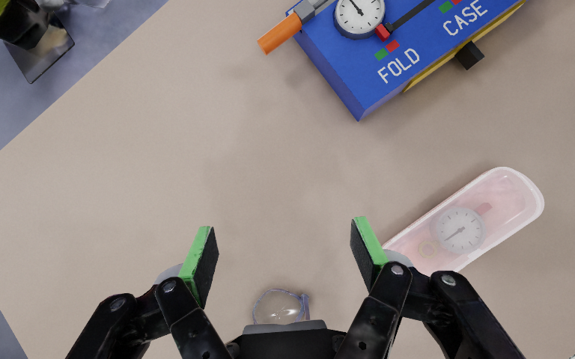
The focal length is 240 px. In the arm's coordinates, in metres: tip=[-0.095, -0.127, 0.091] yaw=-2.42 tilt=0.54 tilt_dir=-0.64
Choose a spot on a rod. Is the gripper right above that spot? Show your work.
Rod: pixel (284, 31)
Going straight down, the gripper lands at: (297, 208)
Gap right in the picture ≈ 0.003 m
Gap up in the picture ≈ 0.179 m
Picture right, in the arm's axes = (cos(yaw), sin(yaw)) = (cos(-2.42), sin(-2.42)) = (-0.751, -0.661)
Picture up, in the arm's axes = (-sin(yaw), cos(yaw)) = (0.661, -0.751)
Move = gap right · picture right + gap up · picture up = 0.003 · (-0.751, -0.661) + 0.179 · (0.661, -0.751) = (0.116, -0.136) m
Goal = tip + move = (-0.095, -0.127) + (0.116, -0.136) = (0.021, -0.263) m
Length of the move = √(0.116² + (-0.136)²) = 0.179 m
Lined up (within 0.02 m)? 0.179 ≥ 0.02, so no
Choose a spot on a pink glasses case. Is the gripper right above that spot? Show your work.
Pink glasses case: pixel (507, 207)
Going straight down, the gripper lands at: (297, 208)
Gap right in the picture ≈ 0.195 m
Gap up in the picture ≈ -0.007 m
Picture right, in the arm's axes = (cos(yaw), sin(yaw)) = (cos(-2.42), sin(-2.42)) = (-0.751, -0.661)
Picture up, in the arm's axes = (-sin(yaw), cos(yaw)) = (0.661, -0.751)
Move = gap right · picture right + gap up · picture up = 0.195 · (-0.751, -0.661) + (-0.007) · (0.661, -0.751) = (-0.151, -0.124) m
Goal = tip + move = (-0.095, -0.127) + (-0.151, -0.124) = (-0.246, -0.251) m
Length of the move = √((-0.151)² + (-0.124)²) = 0.195 m
Lined up (within 0.02 m)? 0.195 ≥ 0.02, so no
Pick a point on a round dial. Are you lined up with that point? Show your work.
Round dial: pixel (350, 24)
Going straight down, the gripper lands at: (297, 208)
Gap right in the picture ≈ 0.067 m
Gap up in the picture ≈ 0.177 m
Picture right, in the arm's axes = (cos(yaw), sin(yaw)) = (cos(-2.42), sin(-2.42)) = (-0.751, -0.661)
Picture up, in the arm's axes = (-sin(yaw), cos(yaw)) = (0.661, -0.751)
Move = gap right · picture right + gap up · picture up = 0.067 · (-0.751, -0.661) + 0.177 · (0.661, -0.751) = (0.067, -0.177) m
Goal = tip + move = (-0.095, -0.127) + (0.067, -0.177) = (-0.028, -0.304) m
Length of the move = √(0.067² + (-0.177)²) = 0.189 m
Lined up (within 0.02 m)? 0.189 ≥ 0.02, so no
